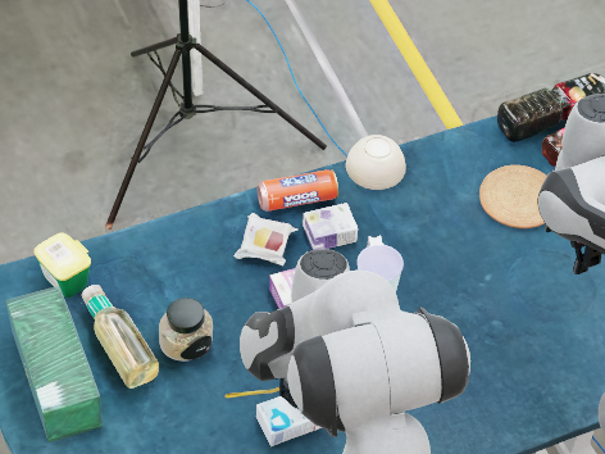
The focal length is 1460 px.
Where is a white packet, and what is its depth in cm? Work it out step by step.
Pixel: (265, 231)
Edge pixels: (244, 234), (284, 248)
Apparent span = √((284 − 244)² + (248 − 234)²) = 42 px
Real span ≈ 7.8 cm
Depth = focal length × real span / apparent span = 1460 × 7.8 / 42 = 271.1 cm
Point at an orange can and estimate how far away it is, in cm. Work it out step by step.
Pixel: (310, 182)
Edge pixels: (257, 197), (336, 183)
Apparent span = √((336 − 257)² + (197 − 183)²) = 80 px
Real span ≈ 15.2 cm
Depth = focal length × real span / apparent span = 1460 × 15.2 / 80 = 277.4 cm
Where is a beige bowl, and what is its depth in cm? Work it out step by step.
Pixel: (371, 169)
Edge pixels: (346, 162), (404, 162)
Apparent span = 404 − 346 = 58 px
Real span ≈ 11.2 cm
Depth = focal length × real span / apparent span = 1460 × 11.2 / 58 = 281.9 cm
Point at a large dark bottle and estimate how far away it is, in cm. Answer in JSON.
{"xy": [533, 119], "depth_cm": 285.7}
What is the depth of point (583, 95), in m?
2.888
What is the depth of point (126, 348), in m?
2.487
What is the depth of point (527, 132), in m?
2.876
